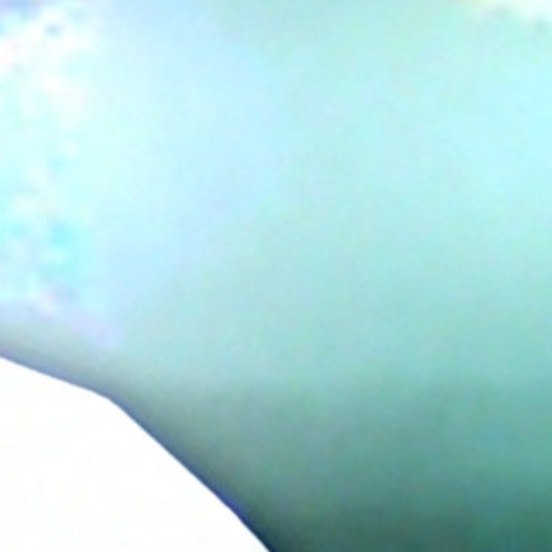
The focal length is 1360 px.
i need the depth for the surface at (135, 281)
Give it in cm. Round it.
17 centimeters
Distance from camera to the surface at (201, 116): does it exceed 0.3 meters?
no
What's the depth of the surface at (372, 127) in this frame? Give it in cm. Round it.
17 centimeters
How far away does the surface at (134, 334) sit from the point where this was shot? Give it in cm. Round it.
17 centimeters
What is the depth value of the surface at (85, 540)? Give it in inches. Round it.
6 inches
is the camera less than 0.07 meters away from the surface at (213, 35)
no
